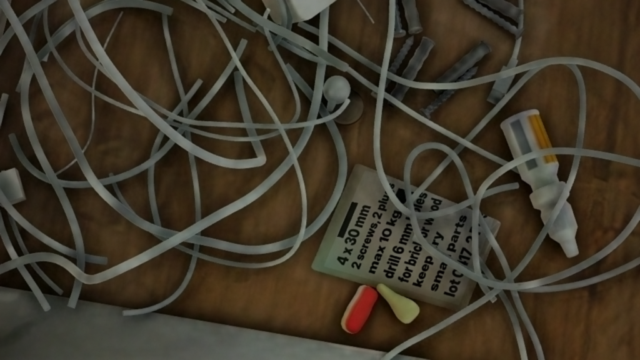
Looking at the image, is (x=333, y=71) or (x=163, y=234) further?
(x=333, y=71)

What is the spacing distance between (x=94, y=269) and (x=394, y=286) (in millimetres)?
154

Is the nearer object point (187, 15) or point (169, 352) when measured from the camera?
point (169, 352)

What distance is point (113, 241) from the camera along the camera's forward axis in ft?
2.502

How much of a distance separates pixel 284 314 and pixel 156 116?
12.8 centimetres

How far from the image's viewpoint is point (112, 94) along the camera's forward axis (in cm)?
78.2

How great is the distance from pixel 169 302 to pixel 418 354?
0.127m

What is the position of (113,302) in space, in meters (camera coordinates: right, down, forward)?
(-0.105, 0.062, 0.755)

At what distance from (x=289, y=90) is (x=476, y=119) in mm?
99

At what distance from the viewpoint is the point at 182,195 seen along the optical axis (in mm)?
766

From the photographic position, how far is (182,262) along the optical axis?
0.758 m

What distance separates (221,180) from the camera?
2.517ft

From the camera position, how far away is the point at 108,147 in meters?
0.775

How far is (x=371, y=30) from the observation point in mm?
783

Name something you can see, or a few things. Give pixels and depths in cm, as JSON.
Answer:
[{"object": "tangled white cables", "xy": [334, 88], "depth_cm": 75.7}, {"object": "grey wall plug", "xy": [510, 9], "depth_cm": 77.4}, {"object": "ear plug", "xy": [364, 306], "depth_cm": 73.7}, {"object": "screw", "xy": [443, 97], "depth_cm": 76.6}]

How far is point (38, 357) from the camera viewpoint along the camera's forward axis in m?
0.737

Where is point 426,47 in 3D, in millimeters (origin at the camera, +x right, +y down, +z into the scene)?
(55, -69, 771)
